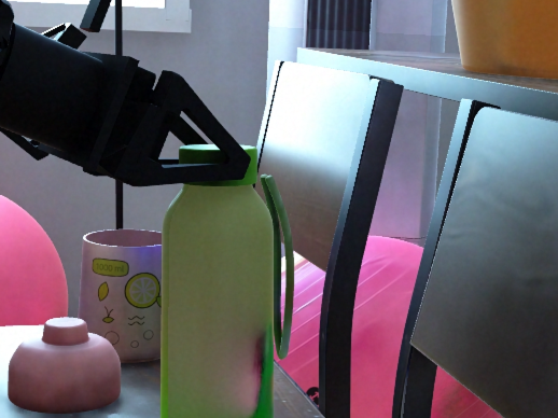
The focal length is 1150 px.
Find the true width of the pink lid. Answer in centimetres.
I'd say 10.5 centimetres.
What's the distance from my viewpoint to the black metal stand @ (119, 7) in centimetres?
The black metal stand @ (119, 7) sits about 221.1 centimetres away.
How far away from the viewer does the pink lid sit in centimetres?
It's 108.4 centimetres away.
